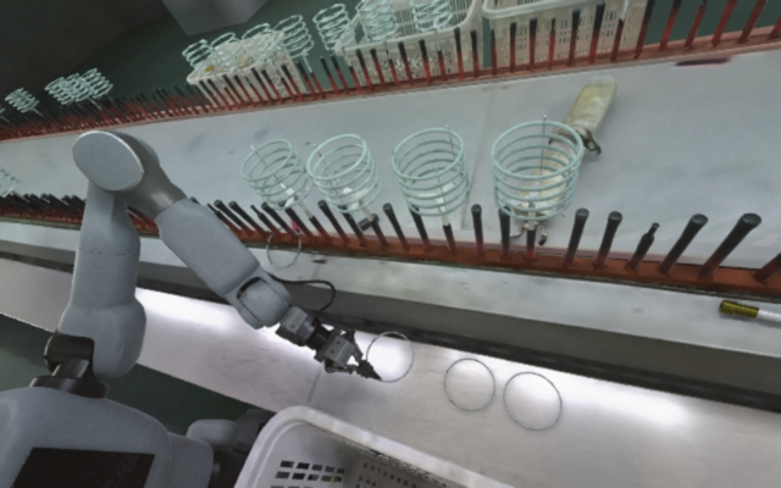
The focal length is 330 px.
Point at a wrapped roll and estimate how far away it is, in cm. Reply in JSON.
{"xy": [587, 112], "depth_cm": 73.5}
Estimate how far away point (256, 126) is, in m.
1.347
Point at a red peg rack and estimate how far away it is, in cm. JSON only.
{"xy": [404, 249], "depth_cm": 73.3}
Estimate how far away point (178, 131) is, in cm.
156.8
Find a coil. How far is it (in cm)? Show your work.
Position in the image: (444, 204)
Edge pixels: (423, 130), (438, 215)
Size in the image = √((438 - 423)² + (215 - 130)²) = 86 px
Actual size ≈ 13.6 cm
Depth = focal length · actual size / size in the image = 330 · 13.6 / 86 = 52.2 cm
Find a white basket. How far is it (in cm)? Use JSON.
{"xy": [309, 426], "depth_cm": 68.2}
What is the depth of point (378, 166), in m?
0.959
